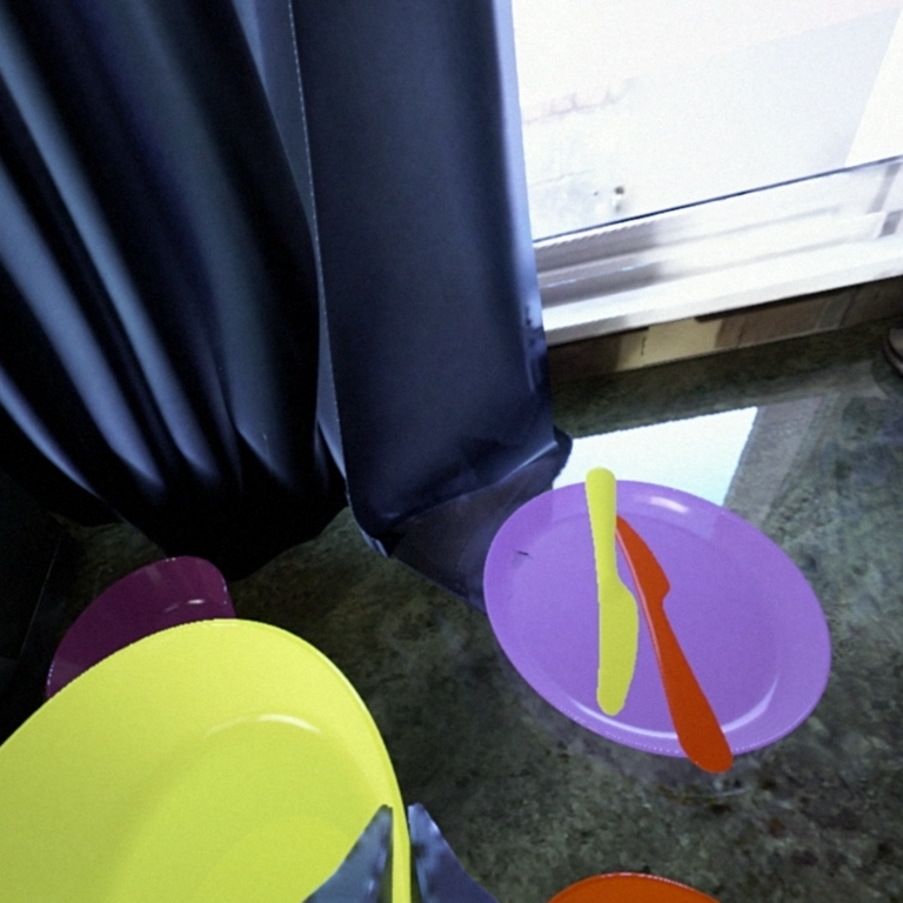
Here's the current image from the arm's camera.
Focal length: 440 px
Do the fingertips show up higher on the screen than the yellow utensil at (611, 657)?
No.
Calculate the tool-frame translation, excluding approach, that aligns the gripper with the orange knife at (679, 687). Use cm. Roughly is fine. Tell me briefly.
Go 14 centimeters right and 7 centimeters down.
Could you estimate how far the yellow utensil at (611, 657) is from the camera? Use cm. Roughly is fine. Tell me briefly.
The camera is 26 centimeters from the yellow utensil.
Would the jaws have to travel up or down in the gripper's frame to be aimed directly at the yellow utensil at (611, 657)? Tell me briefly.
You'd move down.
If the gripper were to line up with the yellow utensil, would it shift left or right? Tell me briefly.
Pretty sure it's right.
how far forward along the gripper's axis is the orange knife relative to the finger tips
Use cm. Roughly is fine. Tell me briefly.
It's 11 centimeters.
